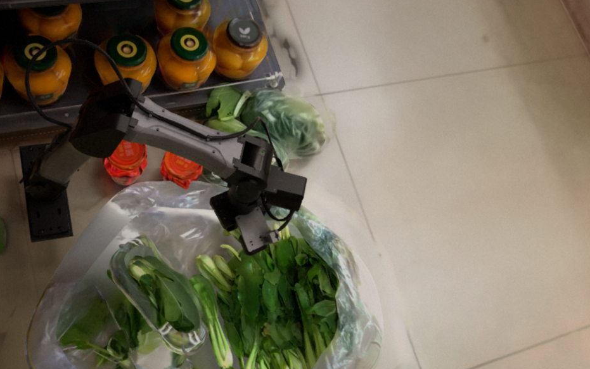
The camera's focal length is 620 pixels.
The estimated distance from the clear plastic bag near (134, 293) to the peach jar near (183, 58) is 52 centimetres.
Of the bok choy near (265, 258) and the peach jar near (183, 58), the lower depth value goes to the bok choy.
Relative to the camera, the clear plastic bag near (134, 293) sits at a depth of 120 centimetres.
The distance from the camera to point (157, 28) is 153 centimetres.
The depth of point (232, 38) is 141 centimetres.
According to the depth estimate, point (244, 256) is 138 centimetres from the camera.
